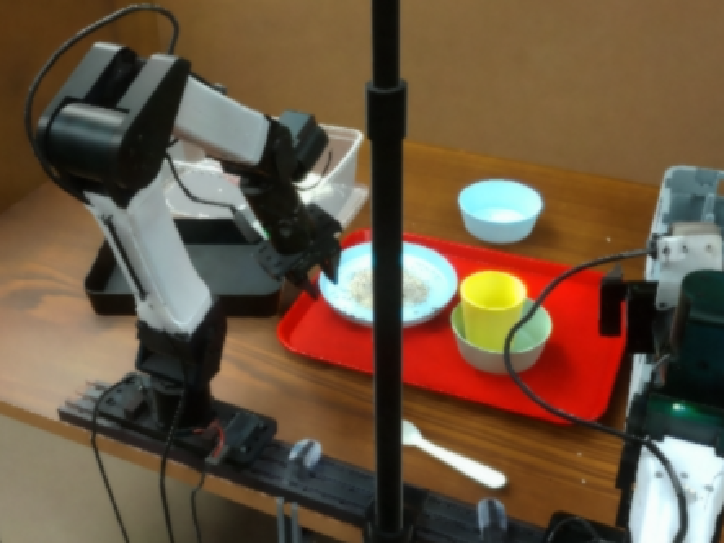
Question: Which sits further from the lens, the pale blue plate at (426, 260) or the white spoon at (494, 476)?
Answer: The pale blue plate

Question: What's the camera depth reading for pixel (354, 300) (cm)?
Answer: Around 127 cm

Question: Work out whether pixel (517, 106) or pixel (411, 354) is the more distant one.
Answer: Pixel (517, 106)

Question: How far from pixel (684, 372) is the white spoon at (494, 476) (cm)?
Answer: Around 29 cm

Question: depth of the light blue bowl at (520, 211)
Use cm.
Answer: Around 144 cm

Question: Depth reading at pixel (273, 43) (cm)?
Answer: Around 167 cm

